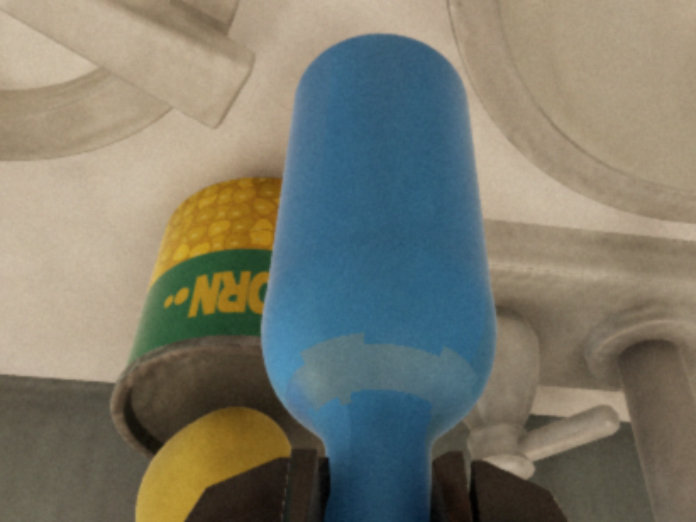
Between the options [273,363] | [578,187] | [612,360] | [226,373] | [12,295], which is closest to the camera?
[273,363]

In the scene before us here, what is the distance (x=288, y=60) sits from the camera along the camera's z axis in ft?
0.58

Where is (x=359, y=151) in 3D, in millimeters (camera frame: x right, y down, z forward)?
(2, -15, 105)

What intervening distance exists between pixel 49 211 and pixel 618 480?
0.693ft

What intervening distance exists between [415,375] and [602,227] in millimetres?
141

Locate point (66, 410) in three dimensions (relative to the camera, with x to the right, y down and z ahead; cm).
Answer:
(-9.7, 5.2, 26.8)

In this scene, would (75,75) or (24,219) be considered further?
(24,219)

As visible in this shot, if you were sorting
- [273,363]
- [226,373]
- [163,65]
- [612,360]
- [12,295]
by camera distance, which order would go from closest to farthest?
[273,363] → [163,65] → [226,373] → [612,360] → [12,295]

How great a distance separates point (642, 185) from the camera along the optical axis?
7.73 inches

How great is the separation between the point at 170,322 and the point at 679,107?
150 mm

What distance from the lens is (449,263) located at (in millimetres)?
93

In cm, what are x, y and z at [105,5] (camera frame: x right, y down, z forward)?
(-4.5, -4.7, 14.2)

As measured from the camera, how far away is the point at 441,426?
0.303 ft

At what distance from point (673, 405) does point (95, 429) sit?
7.33 inches

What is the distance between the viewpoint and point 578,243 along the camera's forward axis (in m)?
0.21

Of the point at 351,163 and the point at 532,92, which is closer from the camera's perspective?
the point at 351,163

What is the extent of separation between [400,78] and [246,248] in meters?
0.08

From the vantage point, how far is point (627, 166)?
197 millimetres

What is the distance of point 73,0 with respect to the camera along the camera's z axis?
0.467 feet

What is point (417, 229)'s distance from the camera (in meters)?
0.10

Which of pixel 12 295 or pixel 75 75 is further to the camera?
pixel 12 295

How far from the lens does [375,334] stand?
0.286ft

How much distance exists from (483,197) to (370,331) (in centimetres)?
12.5
